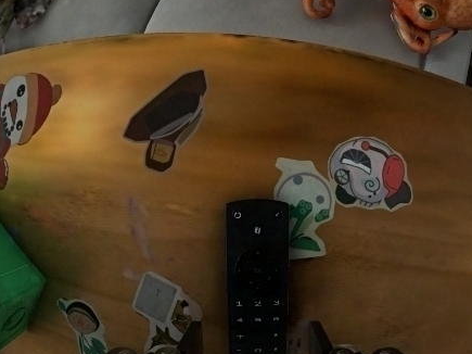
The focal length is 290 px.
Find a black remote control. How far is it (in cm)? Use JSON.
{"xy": [250, 315], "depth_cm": 16.4}
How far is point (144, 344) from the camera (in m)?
0.181
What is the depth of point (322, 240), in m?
0.178
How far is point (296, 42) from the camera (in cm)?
17.3
